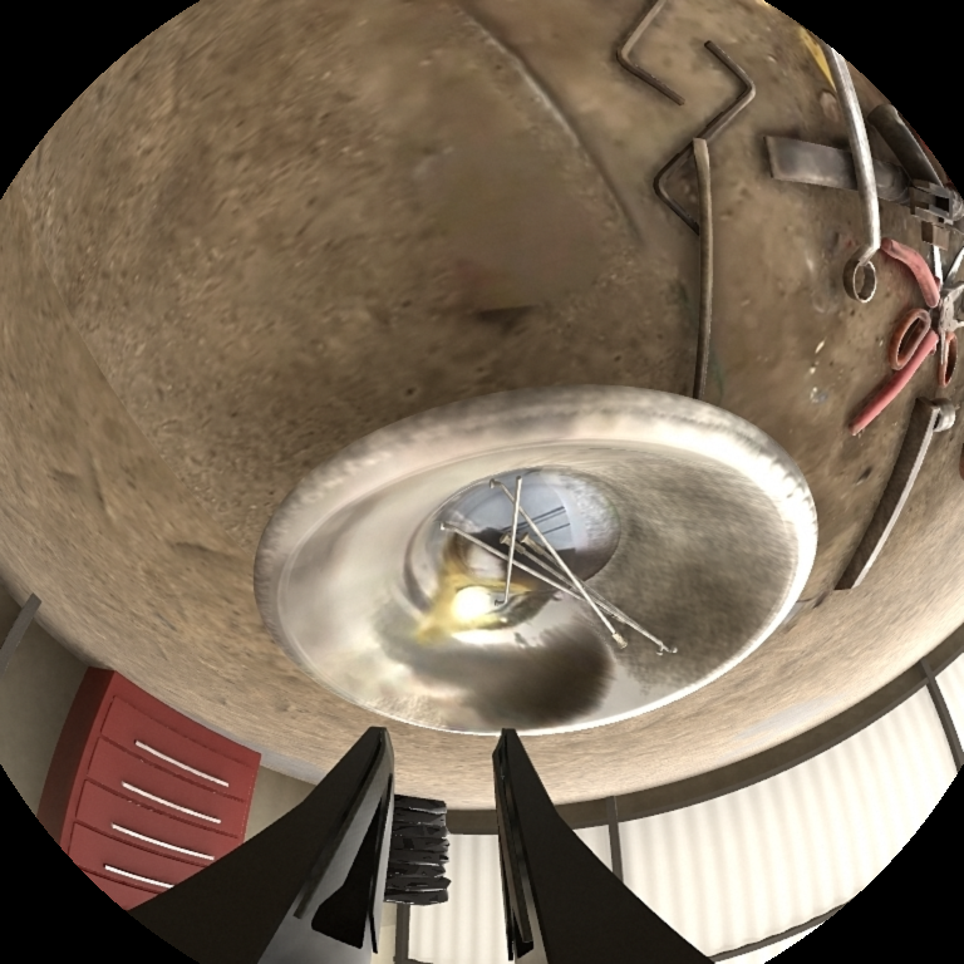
[INFO] measured fingertip distance to the red handled pliers: 37.9 cm
[INFO] fingertip distance (the ring spanner): 29.8 cm
[INFO] the surface at (422,673) left or right of hand: Left
[INFO] TCP to the allen key at (721,117) along tool axis: 8.5 cm
[INFO] shift to point the gripper at the allen key at (721,117): Right: 12.7 cm; up: 23.4 cm
[INFO] lens-to-surface at (851,373) distance: 18.3 cm
[INFO] fingertip-to-scissors at (893,359) displacement: Right: 32.6 cm; up: 13.5 cm; forward: 12.2 cm
[INFO] shift to point the gripper at the surface at (526,155): Right: 2.9 cm; up: 19.7 cm
